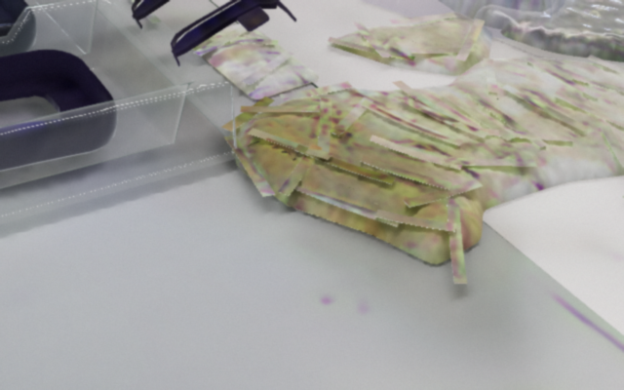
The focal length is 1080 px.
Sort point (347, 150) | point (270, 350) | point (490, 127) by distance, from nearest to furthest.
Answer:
point (270, 350)
point (347, 150)
point (490, 127)

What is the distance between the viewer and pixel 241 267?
29.1cm

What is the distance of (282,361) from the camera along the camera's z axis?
0.265m

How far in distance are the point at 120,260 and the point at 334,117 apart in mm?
90

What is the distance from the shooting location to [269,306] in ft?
0.918

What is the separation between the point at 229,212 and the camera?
12.21 inches

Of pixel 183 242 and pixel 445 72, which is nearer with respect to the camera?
pixel 183 242

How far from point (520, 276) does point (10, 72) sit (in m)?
0.167

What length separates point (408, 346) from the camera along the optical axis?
0.899 feet

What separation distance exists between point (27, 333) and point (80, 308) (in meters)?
0.015

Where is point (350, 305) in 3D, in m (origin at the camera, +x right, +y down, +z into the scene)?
(0.010, 0.029, 0.284)

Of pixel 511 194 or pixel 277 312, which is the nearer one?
pixel 277 312

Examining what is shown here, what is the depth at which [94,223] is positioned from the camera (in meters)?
0.298

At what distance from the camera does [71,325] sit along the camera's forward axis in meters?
0.266

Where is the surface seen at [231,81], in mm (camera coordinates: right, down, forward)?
(-27, -38, 367)

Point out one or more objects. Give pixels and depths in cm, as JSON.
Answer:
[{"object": "clip", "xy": [255, 16], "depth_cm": 32.7}]

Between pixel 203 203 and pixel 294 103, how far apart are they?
5.4 centimetres

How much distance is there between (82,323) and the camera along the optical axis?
0.876ft
